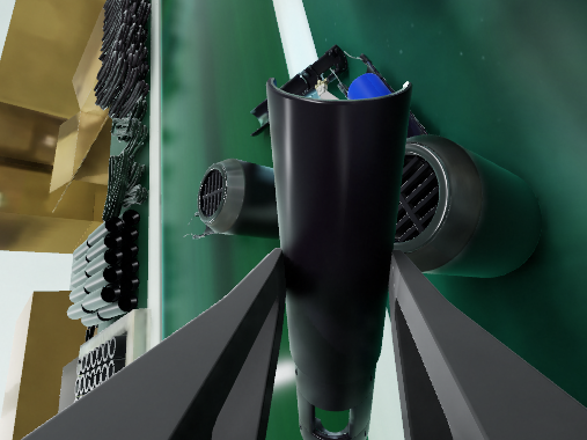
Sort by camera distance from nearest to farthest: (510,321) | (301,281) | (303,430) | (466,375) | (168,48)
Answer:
(466,375) → (301,281) → (303,430) → (510,321) → (168,48)

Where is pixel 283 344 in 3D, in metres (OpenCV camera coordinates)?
(-0.008, 0.129, 0.400)

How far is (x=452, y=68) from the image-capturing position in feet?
0.883

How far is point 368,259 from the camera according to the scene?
0.326 feet

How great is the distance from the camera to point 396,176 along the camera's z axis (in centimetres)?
9.0

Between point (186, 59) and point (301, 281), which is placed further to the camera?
point (186, 59)

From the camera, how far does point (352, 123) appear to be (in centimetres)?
7.5

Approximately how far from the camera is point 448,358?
0.059 metres

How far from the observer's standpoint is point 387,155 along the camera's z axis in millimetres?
83

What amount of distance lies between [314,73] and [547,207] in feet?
0.906

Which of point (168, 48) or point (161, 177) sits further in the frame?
point (168, 48)

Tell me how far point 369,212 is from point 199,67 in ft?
2.301

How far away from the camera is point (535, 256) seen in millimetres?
211

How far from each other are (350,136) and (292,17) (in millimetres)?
456

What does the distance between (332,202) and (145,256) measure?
74.0 centimetres

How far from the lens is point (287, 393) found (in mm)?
385

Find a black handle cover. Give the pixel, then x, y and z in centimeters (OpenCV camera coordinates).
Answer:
(340, 143), at (1.1, -1.7, 7.8)

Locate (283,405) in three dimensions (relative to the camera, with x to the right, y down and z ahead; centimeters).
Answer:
(-0.7, 18.6, 38.8)
